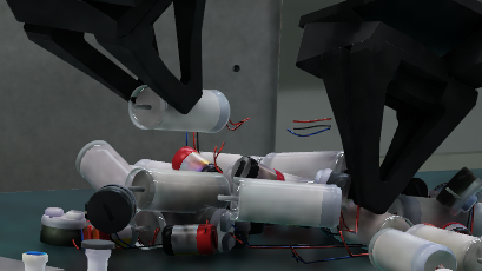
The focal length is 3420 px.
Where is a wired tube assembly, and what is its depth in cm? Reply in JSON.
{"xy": [306, 197], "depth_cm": 160.5}
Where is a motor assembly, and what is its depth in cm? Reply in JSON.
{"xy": [434, 269], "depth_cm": 156.1}
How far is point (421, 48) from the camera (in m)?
1.66
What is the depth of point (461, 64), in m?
1.66
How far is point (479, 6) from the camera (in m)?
1.65
